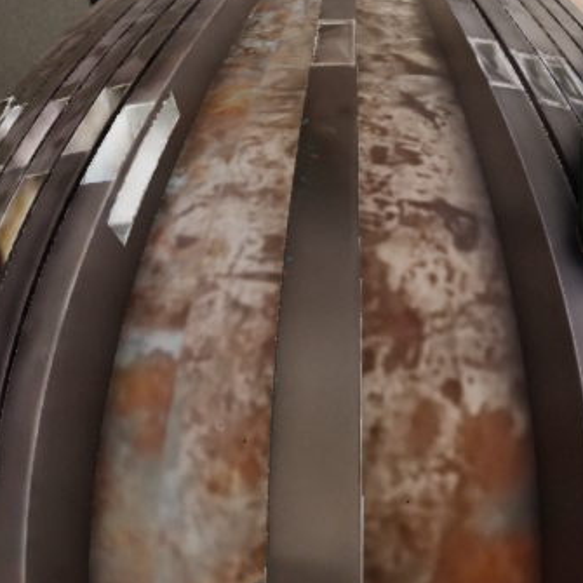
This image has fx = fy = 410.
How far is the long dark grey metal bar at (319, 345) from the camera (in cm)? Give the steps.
Actual size: about 1.8 cm
Edge pixels: (275, 345), (361, 345)
Apparent size = 361 - 275 = 86 px
Distance = focal length * actual size / apparent size = 410 * 1.8 / 86 = 8.6 cm
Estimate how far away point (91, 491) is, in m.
0.119
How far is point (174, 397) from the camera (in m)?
0.137
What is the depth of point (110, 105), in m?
0.165
